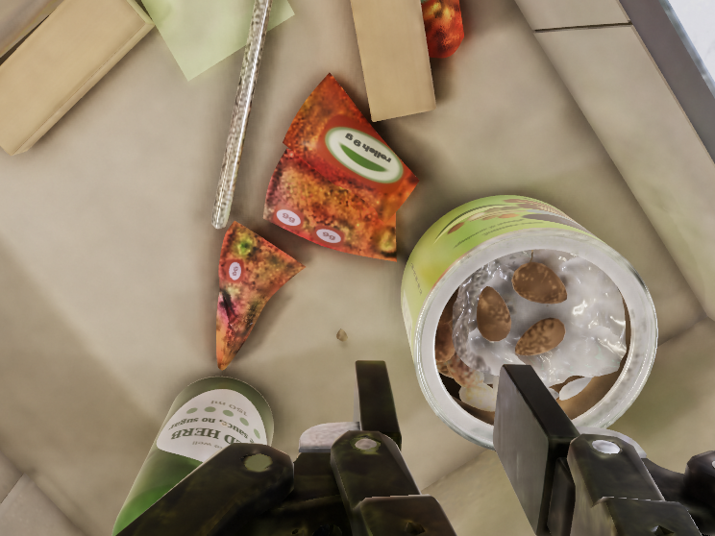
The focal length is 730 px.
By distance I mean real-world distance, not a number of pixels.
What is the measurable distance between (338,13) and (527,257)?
0.391ft

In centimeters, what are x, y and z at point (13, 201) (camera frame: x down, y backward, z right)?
(-2.8, -30.8, -14.5)

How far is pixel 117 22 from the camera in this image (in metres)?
0.274

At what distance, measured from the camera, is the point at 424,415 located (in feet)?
1.112

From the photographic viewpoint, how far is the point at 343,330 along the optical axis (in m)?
0.326

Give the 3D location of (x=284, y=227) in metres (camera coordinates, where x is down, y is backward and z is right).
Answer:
(-0.017, -0.307, -0.030)

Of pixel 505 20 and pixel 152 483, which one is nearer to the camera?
pixel 152 483

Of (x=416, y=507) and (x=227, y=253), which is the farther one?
(x=227, y=253)

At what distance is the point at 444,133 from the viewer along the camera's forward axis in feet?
0.997

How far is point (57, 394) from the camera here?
0.333 m

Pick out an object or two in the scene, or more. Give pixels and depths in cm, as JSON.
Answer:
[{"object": "red sachet", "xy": [337, 120], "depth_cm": 29.4}, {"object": "wooden block", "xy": [383, 35], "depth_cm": 27.9}, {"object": "teaspoon", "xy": [244, 102], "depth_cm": 28.7}, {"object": "red packet", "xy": [353, 222], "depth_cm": 30.5}, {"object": "almond", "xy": [489, 314], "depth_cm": 27.7}]

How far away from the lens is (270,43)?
0.961ft

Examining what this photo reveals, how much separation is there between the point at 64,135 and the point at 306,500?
23.4 cm

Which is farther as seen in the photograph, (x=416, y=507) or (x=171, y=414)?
(x=171, y=414)

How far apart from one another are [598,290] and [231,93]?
0.163m

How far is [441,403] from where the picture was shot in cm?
27.0

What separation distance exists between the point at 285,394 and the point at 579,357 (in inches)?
5.15

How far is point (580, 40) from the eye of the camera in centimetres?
24.9
